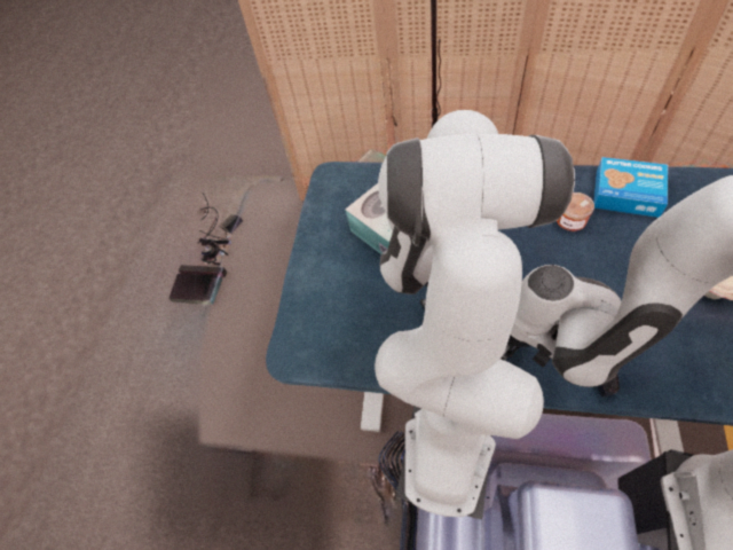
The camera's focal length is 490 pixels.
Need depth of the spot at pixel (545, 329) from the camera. 89.9 centimetres.
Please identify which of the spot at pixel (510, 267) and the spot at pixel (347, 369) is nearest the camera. The spot at pixel (510, 267).
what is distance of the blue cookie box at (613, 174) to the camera 128.3 centimetres.
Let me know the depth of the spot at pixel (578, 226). 125.0 centimetres.
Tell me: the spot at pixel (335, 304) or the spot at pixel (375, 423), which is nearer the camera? The spot at pixel (335, 304).
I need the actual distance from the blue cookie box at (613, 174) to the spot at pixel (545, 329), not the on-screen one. 61.7 centimetres.
